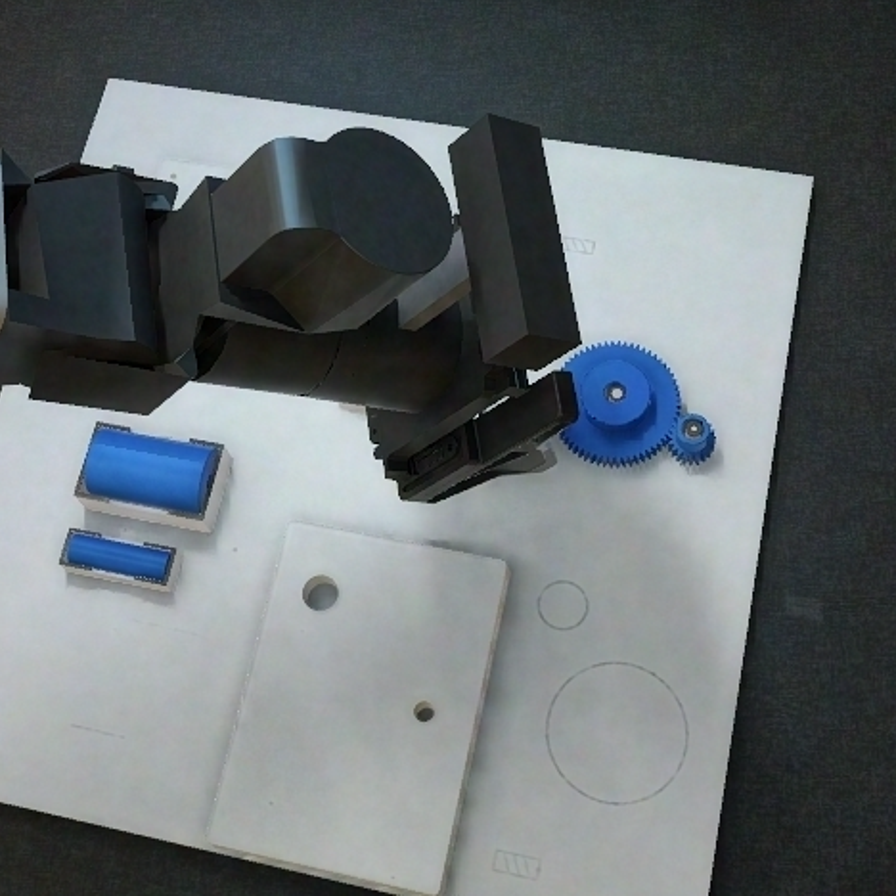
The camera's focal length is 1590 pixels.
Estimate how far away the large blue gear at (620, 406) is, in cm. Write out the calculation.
True span: about 6.1 cm
Edge pixels: (619, 466), (622, 344)
Apparent span = sqrt((622 - 619)^2 + (466 - 344)^2) = 122 px
Distance = focal length * true span / apparent span = 1590 * 6.1 / 122 = 79.5 cm
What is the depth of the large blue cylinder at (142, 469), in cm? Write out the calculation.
True span: about 5.9 cm
Edge pixels: (86, 459), (208, 481)
Apparent span = sqrt((208 - 86)^2 + (481 - 459)^2) = 124 px
Distance = focal length * true span / apparent span = 1590 * 5.9 / 124 = 75.7 cm
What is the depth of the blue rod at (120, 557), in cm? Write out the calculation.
True span: about 4.9 cm
Edge pixels: (68, 547), (166, 567)
Apparent span = sqrt((166 - 68)^2 + (567 - 547)^2) = 100 px
Distance = focal length * true span / apparent span = 1590 * 4.9 / 100 = 77.9 cm
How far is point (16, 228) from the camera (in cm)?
54.4
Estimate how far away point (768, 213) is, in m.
0.806
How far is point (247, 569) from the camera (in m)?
0.761
